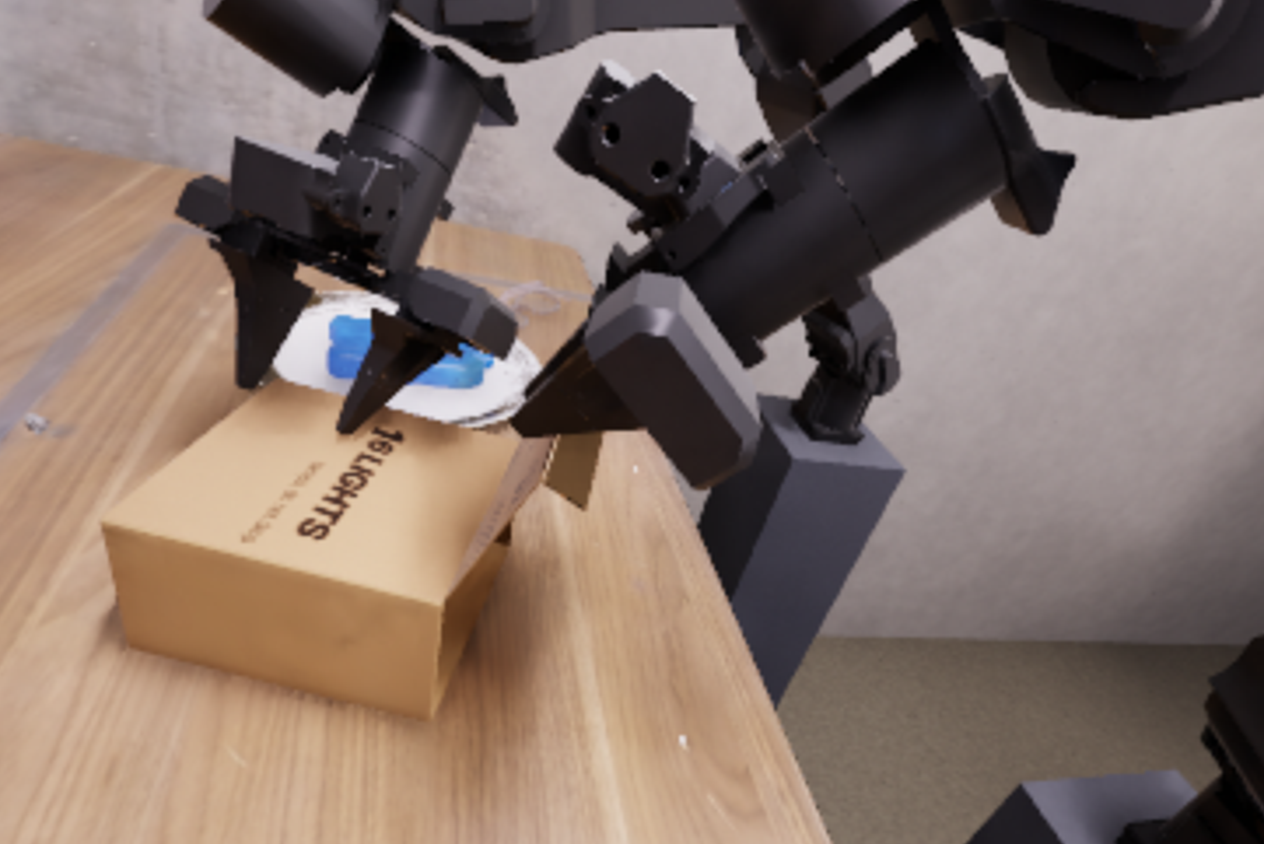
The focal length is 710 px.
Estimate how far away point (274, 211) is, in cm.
32.0
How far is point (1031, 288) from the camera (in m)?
1.365
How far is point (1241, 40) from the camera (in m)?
0.197
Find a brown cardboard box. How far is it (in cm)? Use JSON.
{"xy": [292, 590], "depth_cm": 31.7}
